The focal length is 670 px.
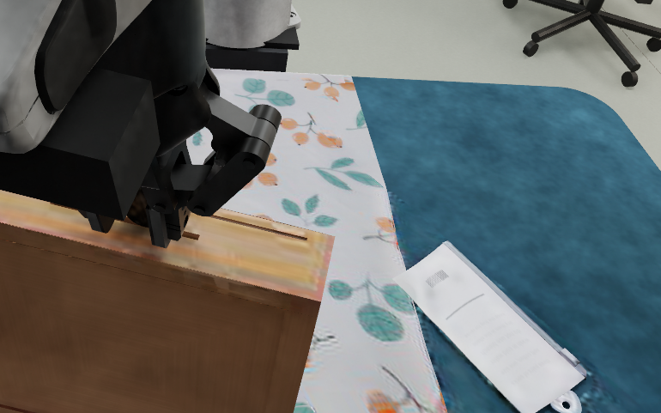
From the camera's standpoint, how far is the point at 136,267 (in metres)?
0.338

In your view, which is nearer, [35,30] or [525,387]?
[35,30]

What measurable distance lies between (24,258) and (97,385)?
119 mm

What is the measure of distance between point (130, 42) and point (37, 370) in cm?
31.7

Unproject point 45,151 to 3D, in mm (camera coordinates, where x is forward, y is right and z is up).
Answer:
(147, -63, 12)

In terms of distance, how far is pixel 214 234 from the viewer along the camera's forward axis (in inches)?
13.77

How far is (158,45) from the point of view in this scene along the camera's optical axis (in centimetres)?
19.7

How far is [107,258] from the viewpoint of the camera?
1.108 ft

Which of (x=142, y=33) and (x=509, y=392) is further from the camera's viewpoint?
(x=509, y=392)

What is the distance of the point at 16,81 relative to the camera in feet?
0.414

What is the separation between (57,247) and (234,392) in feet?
0.461

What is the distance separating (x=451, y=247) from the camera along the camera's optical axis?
67.4cm

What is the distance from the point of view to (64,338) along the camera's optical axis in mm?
402

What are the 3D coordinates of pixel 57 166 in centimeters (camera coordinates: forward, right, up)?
(15.1, -6.2, 0.9)

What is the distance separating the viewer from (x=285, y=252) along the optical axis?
34.9 centimetres

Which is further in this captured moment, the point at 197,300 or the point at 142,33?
the point at 197,300

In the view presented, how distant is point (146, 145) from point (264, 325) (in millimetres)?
205
